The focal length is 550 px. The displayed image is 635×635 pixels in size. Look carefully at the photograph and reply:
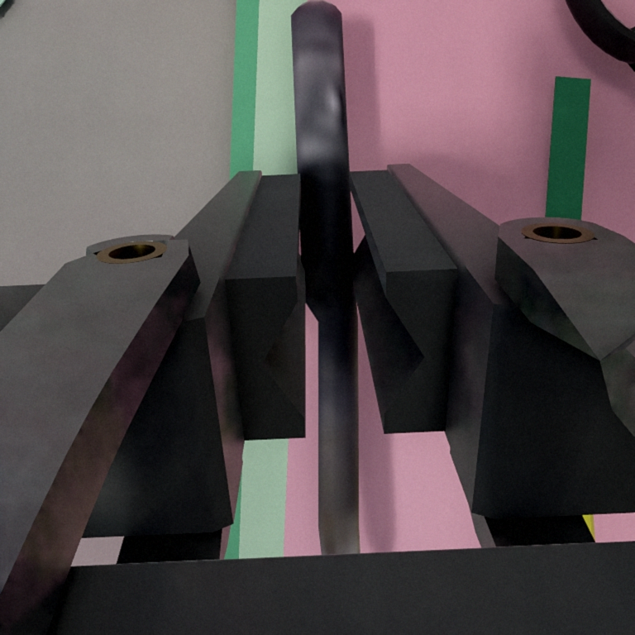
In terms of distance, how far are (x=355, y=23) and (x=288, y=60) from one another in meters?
0.020

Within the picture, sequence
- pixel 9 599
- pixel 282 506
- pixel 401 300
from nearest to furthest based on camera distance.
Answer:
pixel 9 599, pixel 401 300, pixel 282 506

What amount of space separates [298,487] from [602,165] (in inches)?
4.33

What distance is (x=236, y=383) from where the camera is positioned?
63mm

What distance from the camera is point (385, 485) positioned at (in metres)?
0.135

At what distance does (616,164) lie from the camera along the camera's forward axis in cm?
13.8

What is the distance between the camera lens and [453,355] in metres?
0.061

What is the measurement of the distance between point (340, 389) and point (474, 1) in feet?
0.347

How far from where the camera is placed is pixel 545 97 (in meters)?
0.139

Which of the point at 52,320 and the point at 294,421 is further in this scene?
the point at 294,421

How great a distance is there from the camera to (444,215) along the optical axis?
0.073 meters

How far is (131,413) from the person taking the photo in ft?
0.107

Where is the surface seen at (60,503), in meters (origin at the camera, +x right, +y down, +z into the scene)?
(-0.011, 0.008, 0.023)

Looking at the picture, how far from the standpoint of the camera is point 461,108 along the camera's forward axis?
0.139 m

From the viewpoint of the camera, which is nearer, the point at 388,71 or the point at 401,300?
the point at 401,300

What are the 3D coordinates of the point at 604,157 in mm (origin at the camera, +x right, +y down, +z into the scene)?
(72, -40, 138)

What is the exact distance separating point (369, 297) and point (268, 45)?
84 millimetres

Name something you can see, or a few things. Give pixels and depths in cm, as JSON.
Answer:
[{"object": "black pen", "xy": [312, 112], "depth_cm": 11.1}, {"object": "dark green paper strip", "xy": [573, 96], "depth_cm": 13.7}]
